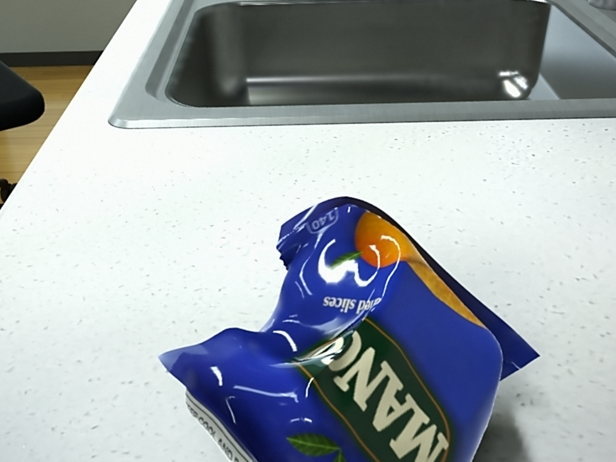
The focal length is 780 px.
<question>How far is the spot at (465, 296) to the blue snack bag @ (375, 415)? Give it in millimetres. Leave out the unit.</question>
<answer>95</answer>
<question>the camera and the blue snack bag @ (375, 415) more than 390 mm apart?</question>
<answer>No.</answer>
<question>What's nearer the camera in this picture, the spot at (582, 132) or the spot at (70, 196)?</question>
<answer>spot at (70, 196)</answer>
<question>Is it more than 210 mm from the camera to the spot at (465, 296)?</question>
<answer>Yes.</answer>
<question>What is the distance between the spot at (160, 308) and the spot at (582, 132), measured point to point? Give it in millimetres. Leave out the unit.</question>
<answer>352</answer>
